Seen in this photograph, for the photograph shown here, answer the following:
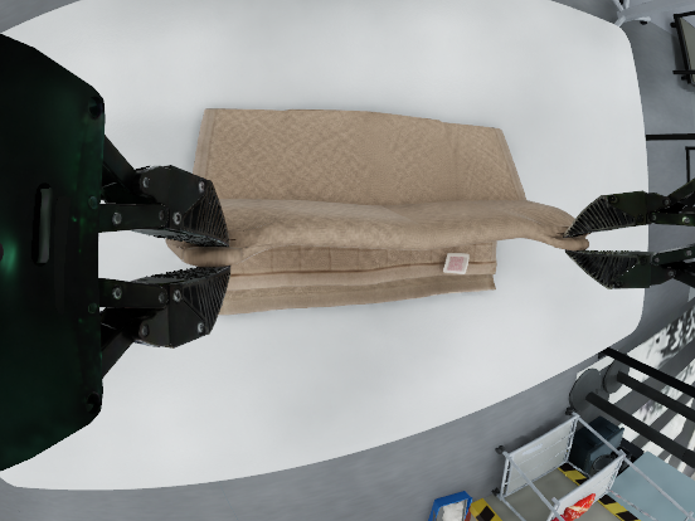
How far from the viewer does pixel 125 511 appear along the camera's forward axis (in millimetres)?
1170

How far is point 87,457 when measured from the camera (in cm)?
33.9

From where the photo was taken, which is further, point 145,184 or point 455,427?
point 455,427

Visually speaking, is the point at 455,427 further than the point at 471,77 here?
Yes

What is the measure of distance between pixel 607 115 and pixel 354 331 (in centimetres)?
52.1

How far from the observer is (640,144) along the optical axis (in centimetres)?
47.8

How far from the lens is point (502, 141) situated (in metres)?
0.379

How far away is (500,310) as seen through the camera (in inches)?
17.52

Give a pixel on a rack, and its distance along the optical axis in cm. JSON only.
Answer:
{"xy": [572, 495], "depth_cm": 122.8}

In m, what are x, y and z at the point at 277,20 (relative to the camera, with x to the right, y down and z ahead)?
(-0.076, -0.248, 0.314)

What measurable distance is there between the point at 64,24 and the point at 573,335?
0.819m

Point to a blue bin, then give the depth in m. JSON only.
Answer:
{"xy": [437, 507], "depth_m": 1.546}

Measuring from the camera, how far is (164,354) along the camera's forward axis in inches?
13.67

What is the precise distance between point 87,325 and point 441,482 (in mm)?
1963

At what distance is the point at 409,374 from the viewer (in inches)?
16.78

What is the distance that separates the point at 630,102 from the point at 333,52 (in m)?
0.533

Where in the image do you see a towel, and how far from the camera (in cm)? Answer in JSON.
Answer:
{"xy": [456, 189], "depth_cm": 34.8}

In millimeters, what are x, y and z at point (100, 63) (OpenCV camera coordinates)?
(-260, -201, 274)

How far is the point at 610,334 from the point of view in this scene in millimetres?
531

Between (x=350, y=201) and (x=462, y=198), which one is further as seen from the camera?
(x=462, y=198)
